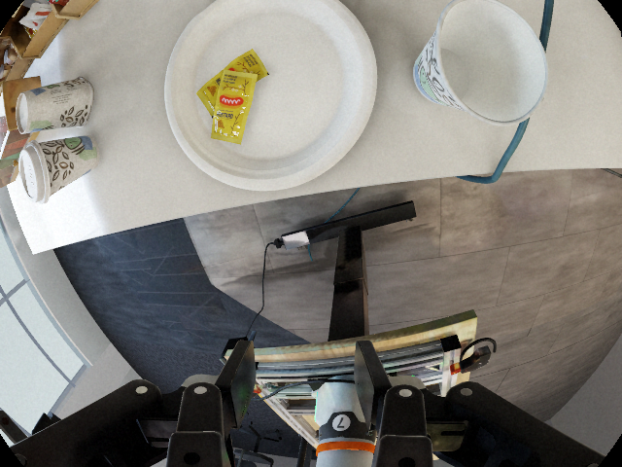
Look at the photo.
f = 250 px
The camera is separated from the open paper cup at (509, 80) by 13 cm.
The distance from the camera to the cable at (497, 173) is 22 cm.
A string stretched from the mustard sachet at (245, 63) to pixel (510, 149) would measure 28 cm.
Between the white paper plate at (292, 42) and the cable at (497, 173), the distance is 25 cm.
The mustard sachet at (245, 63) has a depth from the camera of 21 cm.
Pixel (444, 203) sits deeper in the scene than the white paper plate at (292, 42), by 90 cm.
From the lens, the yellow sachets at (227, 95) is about 23 cm away.
